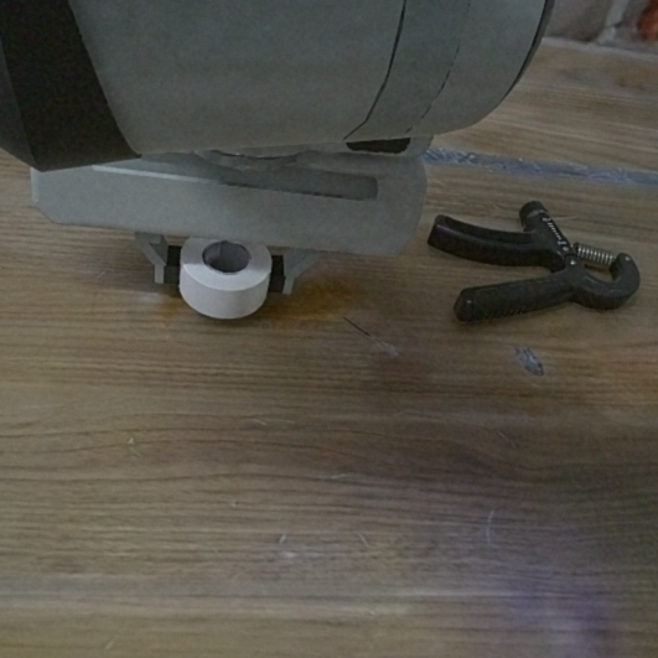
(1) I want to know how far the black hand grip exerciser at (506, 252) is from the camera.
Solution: 47.8 cm
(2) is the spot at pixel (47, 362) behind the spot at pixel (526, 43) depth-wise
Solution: Yes
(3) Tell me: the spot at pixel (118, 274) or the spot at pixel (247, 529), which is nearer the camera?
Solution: The spot at pixel (247, 529)
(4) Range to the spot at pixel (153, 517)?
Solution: 32.4 cm
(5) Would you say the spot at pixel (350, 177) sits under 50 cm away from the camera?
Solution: Yes
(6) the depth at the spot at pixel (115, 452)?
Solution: 34.3 cm
